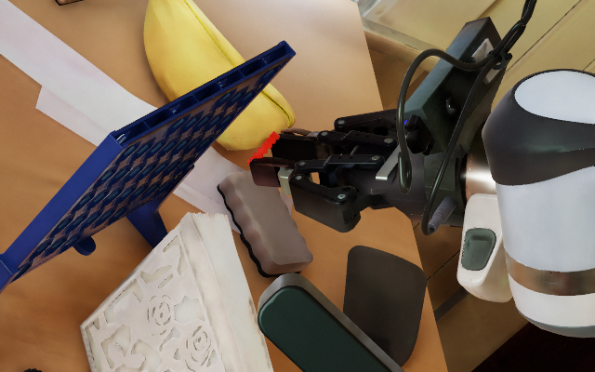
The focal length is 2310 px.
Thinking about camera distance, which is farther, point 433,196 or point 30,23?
point 30,23

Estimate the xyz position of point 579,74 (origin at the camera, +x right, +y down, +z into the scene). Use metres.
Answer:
(0.184, -0.073, 1.508)

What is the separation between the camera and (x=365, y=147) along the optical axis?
171.2 centimetres

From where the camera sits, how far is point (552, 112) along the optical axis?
147.4cm

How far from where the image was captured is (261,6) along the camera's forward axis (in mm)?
2354

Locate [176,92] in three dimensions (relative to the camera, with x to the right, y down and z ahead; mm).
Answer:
(-113, -87, 2150)

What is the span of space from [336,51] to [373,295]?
359mm

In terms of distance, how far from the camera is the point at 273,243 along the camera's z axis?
209.2 centimetres

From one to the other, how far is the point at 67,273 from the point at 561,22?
88.2cm

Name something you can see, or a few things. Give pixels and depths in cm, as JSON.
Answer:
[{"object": "board wiper", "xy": [278, 243], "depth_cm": 209.6}, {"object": "white rectangular block", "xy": [153, 262], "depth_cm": 183.8}, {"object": "paper strip", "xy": [80, 126], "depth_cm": 206.0}, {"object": "red token", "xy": [260, 152], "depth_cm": 172.5}]

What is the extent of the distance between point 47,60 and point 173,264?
0.35m

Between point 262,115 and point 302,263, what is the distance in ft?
0.47

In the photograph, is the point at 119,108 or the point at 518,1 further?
the point at 518,1

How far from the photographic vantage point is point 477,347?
120.91 inches

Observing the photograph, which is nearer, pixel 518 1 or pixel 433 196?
pixel 433 196

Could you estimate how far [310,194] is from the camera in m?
1.67

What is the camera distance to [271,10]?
236.1 centimetres

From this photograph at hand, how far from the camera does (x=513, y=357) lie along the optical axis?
3.15m
